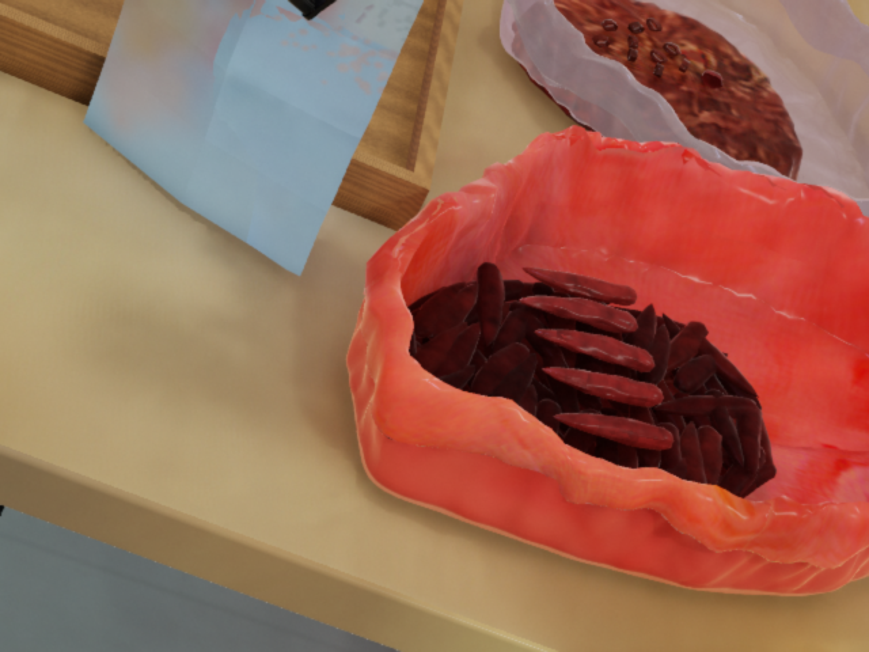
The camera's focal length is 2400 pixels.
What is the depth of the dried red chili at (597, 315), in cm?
97.8
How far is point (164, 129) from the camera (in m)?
0.940
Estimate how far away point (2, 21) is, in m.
0.954
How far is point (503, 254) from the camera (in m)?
1.002
